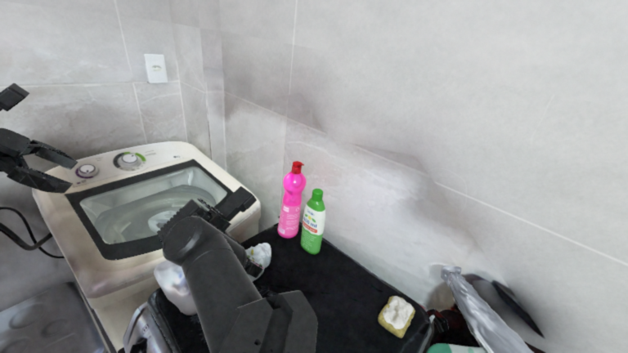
Could you estimate how far the yellow sponge at (x=396, y=323) is from the camera? Roughly is fine.
Answer:
About 0.58 metres.
What's the spatial distance between the yellow sponge at (x=396, y=323) and the surface at (x=461, y=52)? Roughly is fine.
Answer:
About 0.61 metres apart.
Kindly provide the distance between the pink bottle at (x=291, y=186) and the surface at (x=381, y=39). Roughly is fine.
Answer:
I get 0.44 metres.
Guess how far the pink bottle at (x=291, y=186) is from the lens. Roughly is fine.
Answer:
It's about 0.71 metres away.
How far is the surface at (x=212, y=154) located from the surface at (x=56, y=212)? Roughly is fine.
Answer:
Approximately 0.57 metres.
what is distance of the surface at (x=381, y=39) to the camera
Roughly is fine.
Answer:
0.60 metres from the camera.
